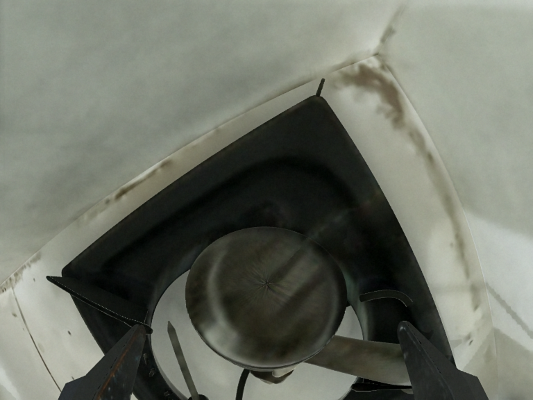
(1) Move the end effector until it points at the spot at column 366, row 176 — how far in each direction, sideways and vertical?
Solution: 2.0 inches right, 1.3 inches up.
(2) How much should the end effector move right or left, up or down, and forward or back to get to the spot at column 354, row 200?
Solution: 1.8 inches right, 0.8 inches up, 2.4 inches forward.
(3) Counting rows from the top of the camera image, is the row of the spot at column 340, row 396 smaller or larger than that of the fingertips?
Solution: Larger.
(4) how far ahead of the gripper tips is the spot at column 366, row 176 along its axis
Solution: Approx. 2.5 inches.
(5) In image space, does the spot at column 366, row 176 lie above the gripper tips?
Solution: Yes.
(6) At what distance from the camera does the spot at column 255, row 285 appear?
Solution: Approx. 4.1 inches.
